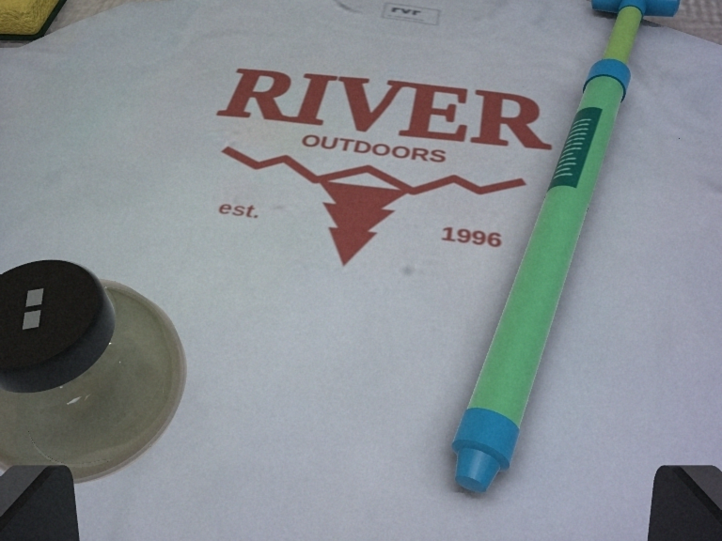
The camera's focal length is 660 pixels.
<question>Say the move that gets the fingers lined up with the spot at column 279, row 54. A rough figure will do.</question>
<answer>left 6 centimetres, up 11 centimetres</answer>
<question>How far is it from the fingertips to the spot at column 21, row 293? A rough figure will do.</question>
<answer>22 centimetres</answer>
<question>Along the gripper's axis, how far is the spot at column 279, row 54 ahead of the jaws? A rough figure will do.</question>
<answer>43 centimetres</answer>
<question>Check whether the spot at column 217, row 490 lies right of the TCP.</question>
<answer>no</answer>
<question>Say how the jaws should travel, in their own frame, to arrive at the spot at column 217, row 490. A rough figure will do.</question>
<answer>left 6 centimetres, down 10 centimetres, forward 17 centimetres</answer>
